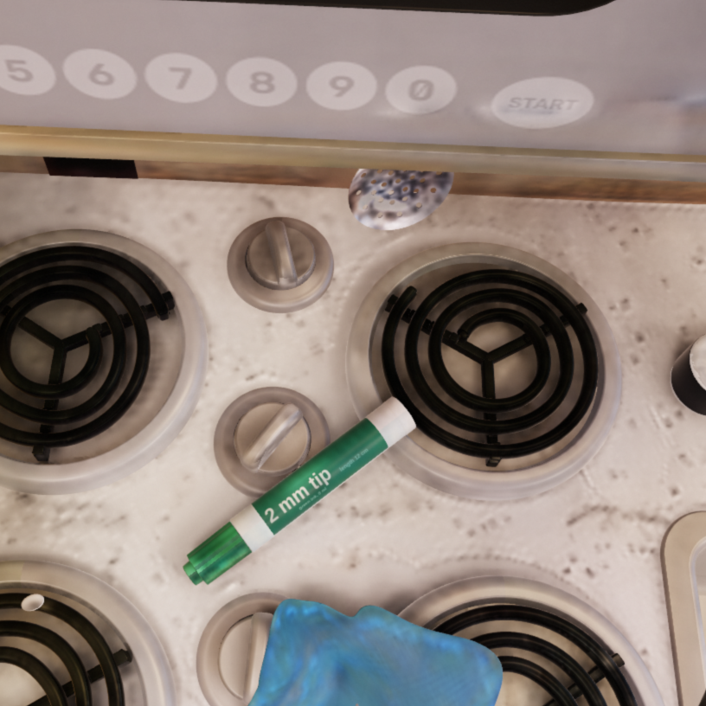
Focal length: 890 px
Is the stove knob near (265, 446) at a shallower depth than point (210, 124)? no
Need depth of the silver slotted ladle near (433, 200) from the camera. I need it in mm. 412
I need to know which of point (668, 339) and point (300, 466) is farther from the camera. point (668, 339)
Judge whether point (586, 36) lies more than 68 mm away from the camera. yes
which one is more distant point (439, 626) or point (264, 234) point (264, 234)
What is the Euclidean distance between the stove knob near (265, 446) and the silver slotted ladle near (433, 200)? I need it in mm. 136
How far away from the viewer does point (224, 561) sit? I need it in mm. 378
